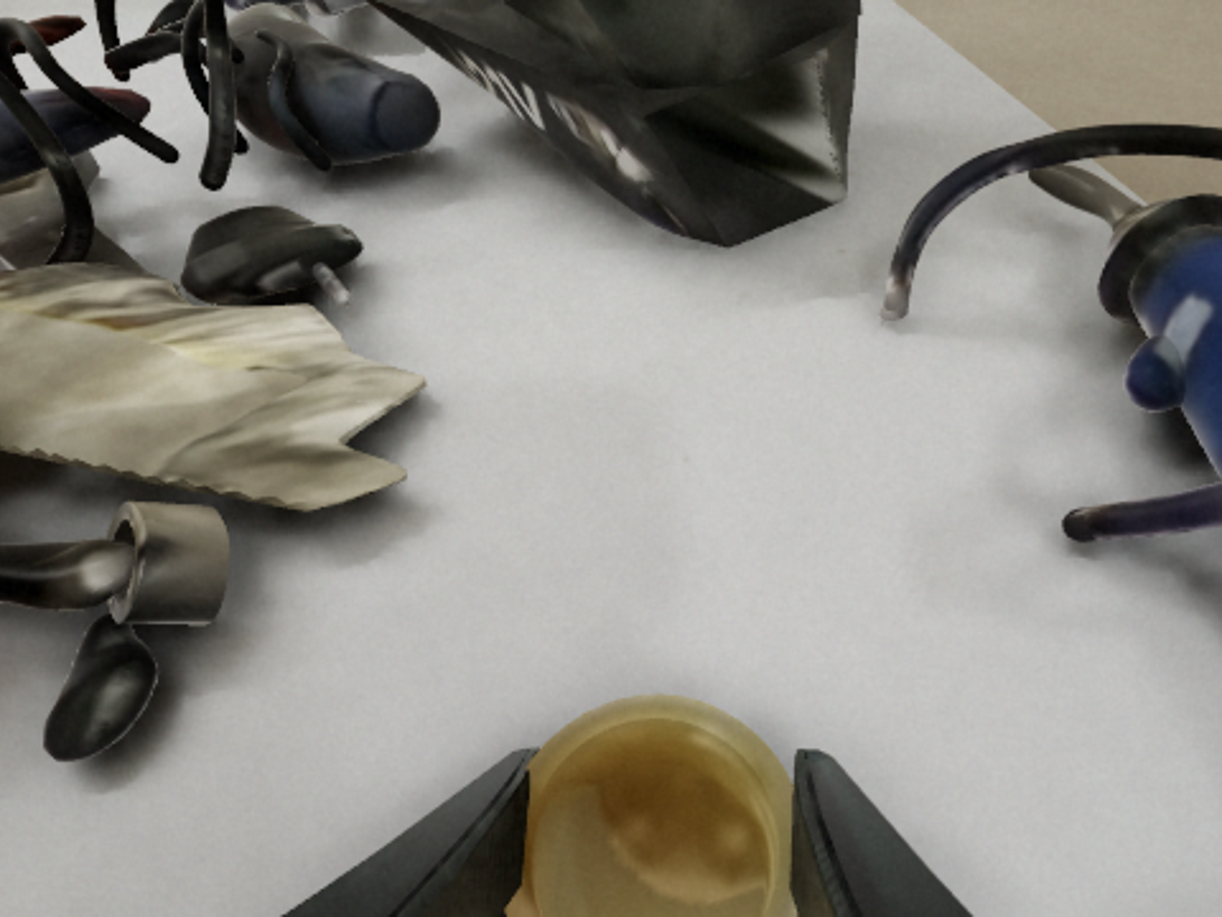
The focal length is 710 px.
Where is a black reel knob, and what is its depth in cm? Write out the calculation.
Location: (77, 729)
Edge pixels: (75, 761), (132, 631)
Size in the image = sqrt((132 - 75)^2 + (761 - 631)^2) = 142 px
Physical size ≈ 1.8 cm
Depth = focal length * physical size / size in the image = 710 * 1.8 / 142 = 9.0 cm
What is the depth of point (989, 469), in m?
0.133
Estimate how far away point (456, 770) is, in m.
0.095
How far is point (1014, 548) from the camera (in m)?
0.121
